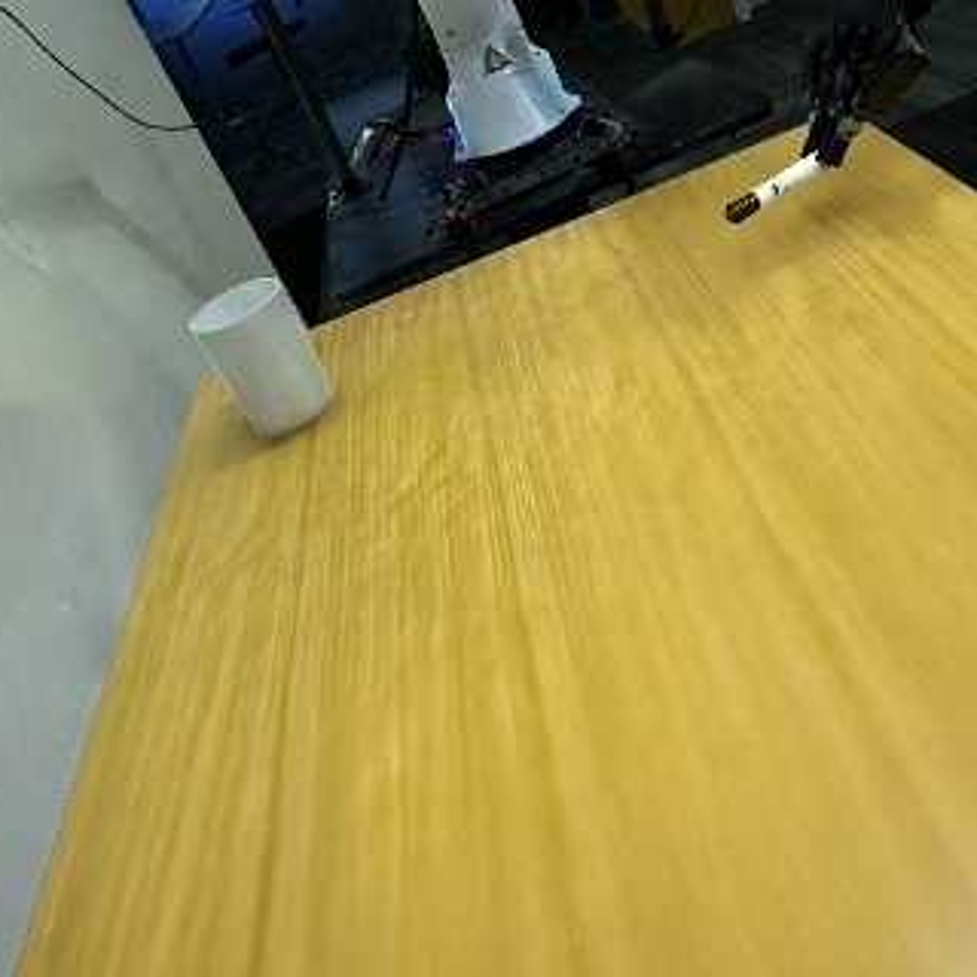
- I need the width of the white mug. Measure in centimetres. Tell me briefly.
- Around 8.5 centimeters, I'd say.
